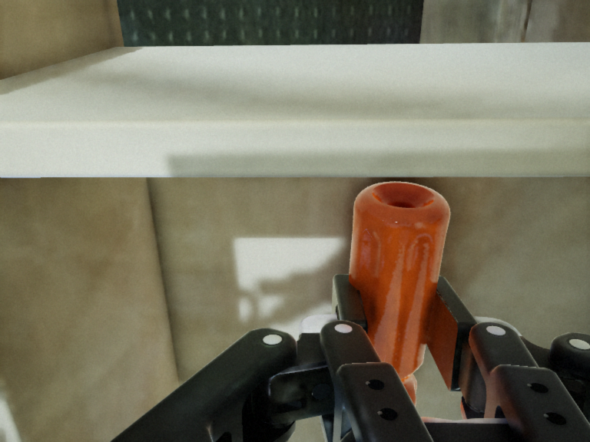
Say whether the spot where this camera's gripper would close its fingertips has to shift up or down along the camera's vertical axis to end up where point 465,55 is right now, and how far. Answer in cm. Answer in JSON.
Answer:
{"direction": "up", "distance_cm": 7.2}

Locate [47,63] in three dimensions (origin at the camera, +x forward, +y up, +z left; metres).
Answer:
(0.120, 0.040, 0.063)

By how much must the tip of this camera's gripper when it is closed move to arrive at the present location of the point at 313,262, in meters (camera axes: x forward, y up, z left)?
(0.011, 0.012, 0.026)

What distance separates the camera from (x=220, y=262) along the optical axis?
0.182 meters

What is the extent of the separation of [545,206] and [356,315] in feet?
0.279

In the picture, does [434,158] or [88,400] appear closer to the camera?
[434,158]

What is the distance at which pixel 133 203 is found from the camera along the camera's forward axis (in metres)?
0.155

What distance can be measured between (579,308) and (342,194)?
0.107 m

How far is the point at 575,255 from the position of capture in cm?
17.6

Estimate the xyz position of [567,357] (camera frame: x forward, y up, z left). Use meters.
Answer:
(0.112, -0.032, -0.065)

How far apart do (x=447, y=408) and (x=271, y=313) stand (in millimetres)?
93

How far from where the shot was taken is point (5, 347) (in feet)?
0.295

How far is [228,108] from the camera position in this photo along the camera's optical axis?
0.072m

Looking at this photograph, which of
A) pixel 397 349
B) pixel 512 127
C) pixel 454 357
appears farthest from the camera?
pixel 397 349

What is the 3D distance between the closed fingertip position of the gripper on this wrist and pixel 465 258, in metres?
0.035

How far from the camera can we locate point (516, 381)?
94mm

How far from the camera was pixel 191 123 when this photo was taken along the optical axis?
0.065 m

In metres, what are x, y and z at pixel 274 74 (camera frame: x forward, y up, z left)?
(0.100, 0.031, 0.004)

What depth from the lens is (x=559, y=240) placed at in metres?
0.173

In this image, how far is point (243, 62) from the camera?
4.65 inches

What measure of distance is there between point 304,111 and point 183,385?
0.207 ft

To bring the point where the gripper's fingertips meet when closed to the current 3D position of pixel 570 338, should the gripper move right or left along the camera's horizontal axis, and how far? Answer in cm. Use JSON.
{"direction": "right", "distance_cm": 3.6}

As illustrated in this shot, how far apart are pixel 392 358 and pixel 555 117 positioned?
109mm

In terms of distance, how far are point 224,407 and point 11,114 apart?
0.213 feet

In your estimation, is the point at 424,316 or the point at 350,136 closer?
the point at 350,136

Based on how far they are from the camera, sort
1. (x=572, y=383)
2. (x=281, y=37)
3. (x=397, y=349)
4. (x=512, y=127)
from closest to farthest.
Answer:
1. (x=512, y=127)
2. (x=572, y=383)
3. (x=397, y=349)
4. (x=281, y=37)

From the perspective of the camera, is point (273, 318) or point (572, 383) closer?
point (572, 383)
